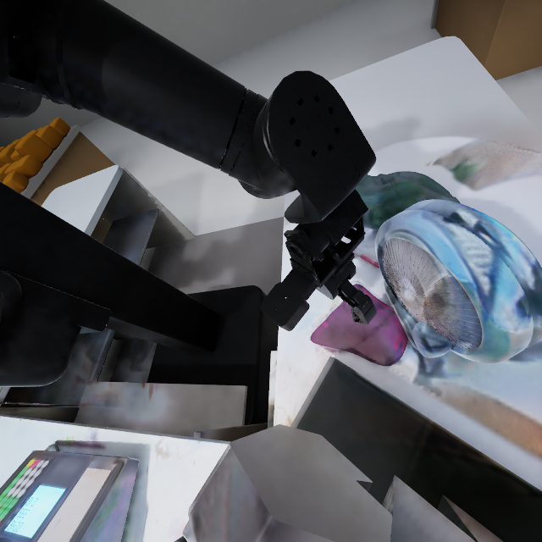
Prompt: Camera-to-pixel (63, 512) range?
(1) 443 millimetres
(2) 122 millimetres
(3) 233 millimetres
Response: (1)

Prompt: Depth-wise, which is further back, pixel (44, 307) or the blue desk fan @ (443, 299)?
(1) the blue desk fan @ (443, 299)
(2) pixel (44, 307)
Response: (2)

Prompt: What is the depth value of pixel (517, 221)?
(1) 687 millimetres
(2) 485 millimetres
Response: (2)

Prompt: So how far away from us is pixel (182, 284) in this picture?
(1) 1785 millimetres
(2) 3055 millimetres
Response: (1)

